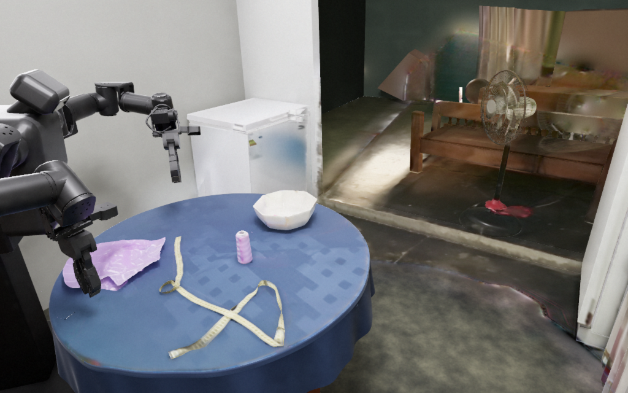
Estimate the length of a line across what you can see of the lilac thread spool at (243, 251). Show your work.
Real size ≈ 11.0 cm
Edges: (241, 230), (245, 264)
Size in the image = √((245 − 241)² + (264 − 230)²) = 34 px
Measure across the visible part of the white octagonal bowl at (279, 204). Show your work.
Real size ≈ 21.9 cm
Edges: (254, 208), (313, 211)
Size in the image = √((313 − 254)² + (211 − 208)²) = 59 px
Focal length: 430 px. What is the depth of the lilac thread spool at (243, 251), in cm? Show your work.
Distance from the camera = focal length × real size / size in the image = 430 × 11.0 / 34 = 139.1 cm
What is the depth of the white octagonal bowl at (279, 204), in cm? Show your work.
Distance from the camera = focal length × real size / size in the image = 430 × 21.9 / 59 = 159.6 cm
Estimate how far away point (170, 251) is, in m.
1.470
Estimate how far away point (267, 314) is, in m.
1.166
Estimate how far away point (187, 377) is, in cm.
100.1
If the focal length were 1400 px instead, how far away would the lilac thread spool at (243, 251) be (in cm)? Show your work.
Distance from the camera = focal length × real size / size in the image = 1400 × 11.0 / 34 = 452.9 cm
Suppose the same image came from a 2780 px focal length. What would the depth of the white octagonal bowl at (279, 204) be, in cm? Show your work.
Distance from the camera = focal length × real size / size in the image = 2780 × 21.9 / 59 = 1031.9 cm
